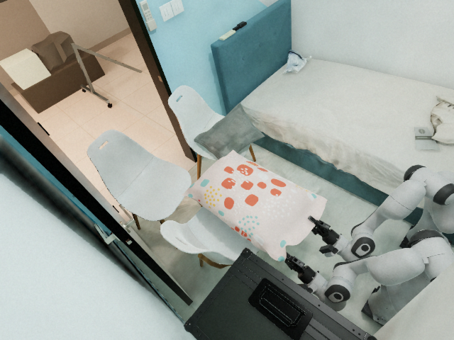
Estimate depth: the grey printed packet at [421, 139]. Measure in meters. 1.71 meters
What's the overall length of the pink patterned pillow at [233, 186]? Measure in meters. 0.64 meters
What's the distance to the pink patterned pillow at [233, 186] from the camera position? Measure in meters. 1.45 meters
